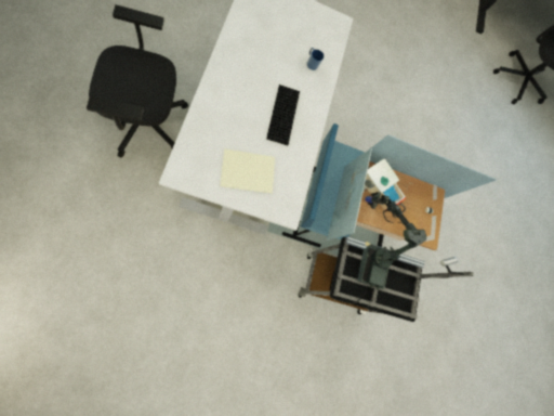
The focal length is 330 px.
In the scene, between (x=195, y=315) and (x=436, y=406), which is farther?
(x=436, y=406)

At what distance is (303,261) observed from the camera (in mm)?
2478

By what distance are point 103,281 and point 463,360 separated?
9.036ft

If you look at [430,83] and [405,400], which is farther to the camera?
[430,83]

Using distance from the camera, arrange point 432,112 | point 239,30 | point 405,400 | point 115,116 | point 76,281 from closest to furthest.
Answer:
point 115,116 < point 239,30 < point 76,281 < point 405,400 < point 432,112

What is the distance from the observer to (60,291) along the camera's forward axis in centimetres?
205.3

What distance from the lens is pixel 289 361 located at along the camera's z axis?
2.292 metres

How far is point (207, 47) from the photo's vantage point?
2.689m

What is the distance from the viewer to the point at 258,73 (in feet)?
6.295

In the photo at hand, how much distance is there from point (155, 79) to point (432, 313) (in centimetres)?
265.1

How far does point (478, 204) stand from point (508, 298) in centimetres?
84.7

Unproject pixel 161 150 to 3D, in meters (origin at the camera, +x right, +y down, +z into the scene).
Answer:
(-0.845, -0.424, 2.408)

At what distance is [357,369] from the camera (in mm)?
2393

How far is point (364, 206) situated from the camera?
193.5 cm

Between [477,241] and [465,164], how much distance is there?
0.720m

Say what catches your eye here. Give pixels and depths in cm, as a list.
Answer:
- drawer box (387, 171): 190.5 cm
- desk mug (313, 60): 193.1 cm
- computer keyboard (277, 128): 185.0 cm

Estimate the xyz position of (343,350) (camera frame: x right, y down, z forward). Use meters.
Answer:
(0.486, 1.039, 2.400)

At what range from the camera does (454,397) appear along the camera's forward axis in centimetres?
252.8
